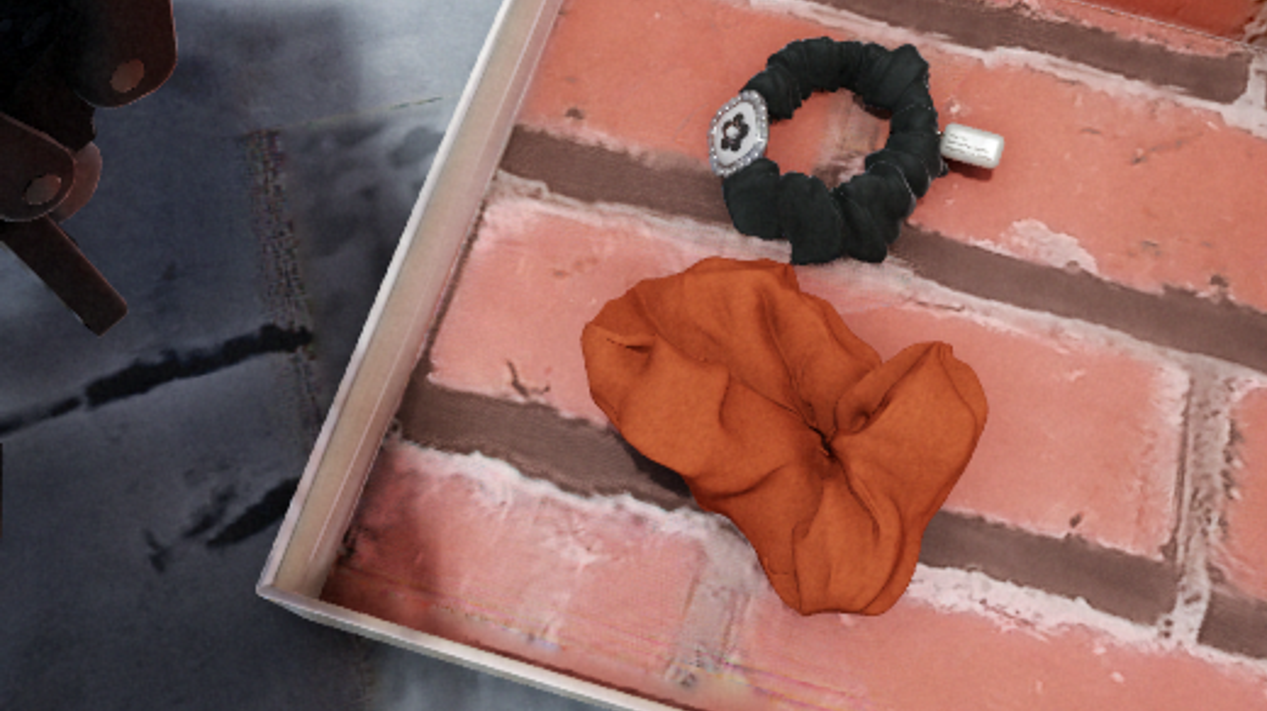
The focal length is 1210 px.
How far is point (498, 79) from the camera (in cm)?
32.2
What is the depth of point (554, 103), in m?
0.344
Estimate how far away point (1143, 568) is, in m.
0.305
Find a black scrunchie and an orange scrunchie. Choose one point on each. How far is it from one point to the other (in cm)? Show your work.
Black scrunchie: pixel (812, 232), depth ~ 32.3 cm
Orange scrunchie: pixel (685, 361), depth ~ 25.6 cm
Difference across the image ~ 4.3 cm
Depth difference = 32.3 - 25.6 = 6.7 cm
Total distance = sqrt(difference across the image**2 + depth difference**2) = sqrt(4.3**2 + 6.7**2) = 8.0 cm
